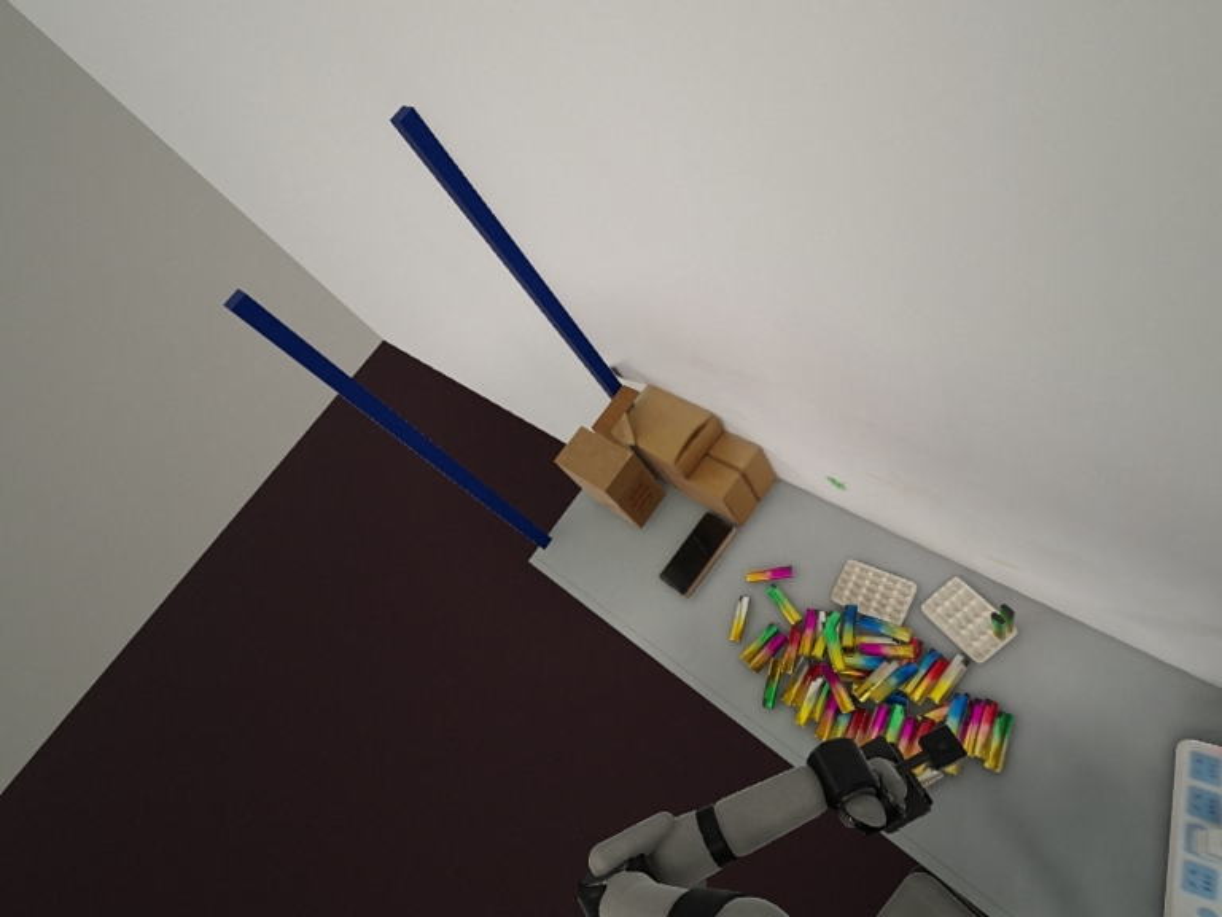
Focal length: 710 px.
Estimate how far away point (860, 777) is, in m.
0.780
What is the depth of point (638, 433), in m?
1.335
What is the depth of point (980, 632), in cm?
107.9
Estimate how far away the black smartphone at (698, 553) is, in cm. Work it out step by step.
True size ~ 16.0 cm
Edges: (673, 588), (723, 520)
Size in the image = sqrt((723 - 673)**2 + (588 - 520)**2) = 84 px
Distance from the camera = focal length * true size / size in the image = 710 * 16.0 / 84 = 135.2 cm
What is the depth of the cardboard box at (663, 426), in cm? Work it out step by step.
True size ~ 18.0 cm
Edges: (628, 408), (709, 451)
Size in the image = sqrt((709 - 628)**2 + (451 - 408)**2) = 92 px
Distance from the camera = focal length * true size / size in the image = 710 * 18.0 / 92 = 138.9 cm
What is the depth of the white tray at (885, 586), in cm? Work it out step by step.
True size ~ 11.9 cm
Edges: (838, 579), (909, 606)
Size in the image = sqrt((909 - 838)**2 + (606 - 579)**2) = 76 px
Distance from the camera = focal length * true size / size in the image = 710 * 11.9 / 76 = 111.2 cm
